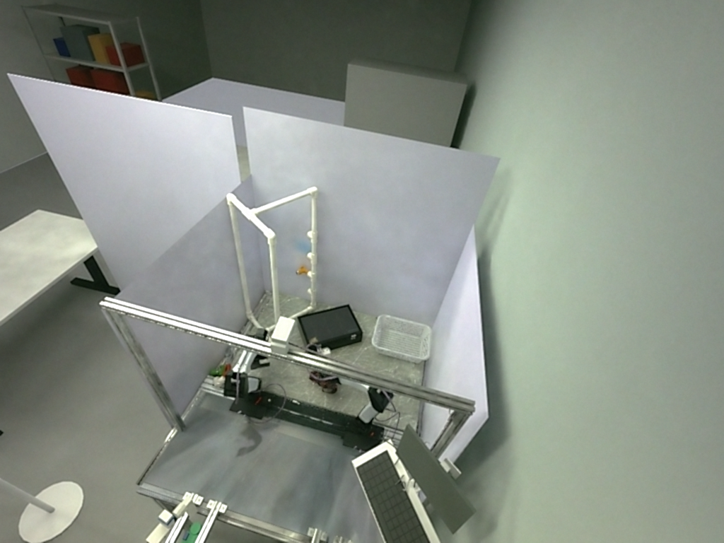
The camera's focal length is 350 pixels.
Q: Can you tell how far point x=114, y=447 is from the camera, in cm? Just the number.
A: 227
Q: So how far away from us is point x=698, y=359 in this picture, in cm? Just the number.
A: 49
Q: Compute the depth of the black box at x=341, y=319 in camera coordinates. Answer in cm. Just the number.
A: 218
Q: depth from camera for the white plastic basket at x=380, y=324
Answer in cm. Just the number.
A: 224
